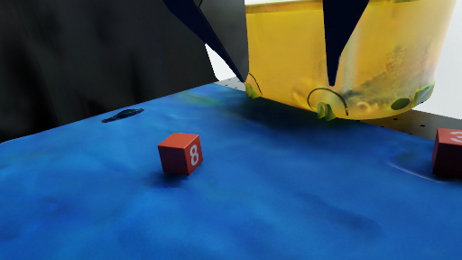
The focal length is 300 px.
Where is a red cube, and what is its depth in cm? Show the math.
Position in the image: (174, 160)
Endpoints: (158, 154), (201, 154)
Size in the image = 201 − 158 = 43 px
Actual size ≈ 4.2 cm
Distance = focal length × actual size / size in the image = 300 × 4.2 / 43 = 29.3 cm
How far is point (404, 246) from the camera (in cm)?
17.5
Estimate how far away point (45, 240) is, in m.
0.222
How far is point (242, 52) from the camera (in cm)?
21.2
